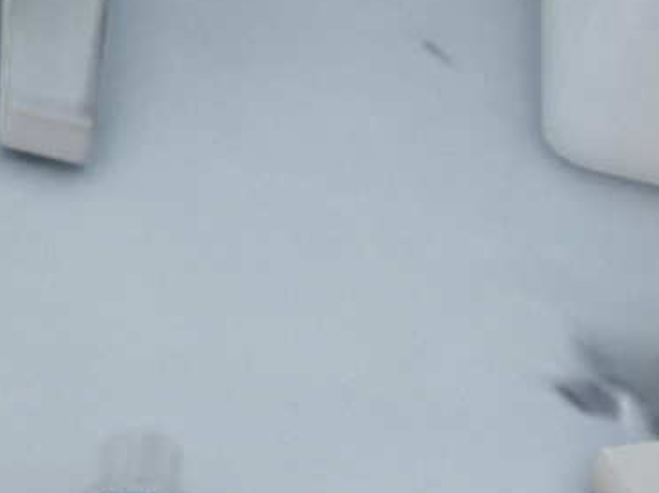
> Distance from the point at <497, 249> to the point at <579, 336>, in meters?
0.036 meters.
> How far is the point at <165, 54> from me, looking through this camera, in meters?
0.760 meters.
> the depth at the point at <579, 336>, in meters?
0.709 meters.
> How far is the point at <97, 406> from where the picture was taken, in meters?
0.648 meters.
> Give me the depth of the point at <2, 245>. I need it in meters.
0.683 meters.
> Checking: how far is the point at <179, 181> from my camera right now, in meters?
0.719 meters.
> Need depth of the point at <468, 124> from the camera. I need it in meters.
0.769 meters.
> How far is the point at <497, 249> from me, looking through this camera, in meters?
0.729 meters.
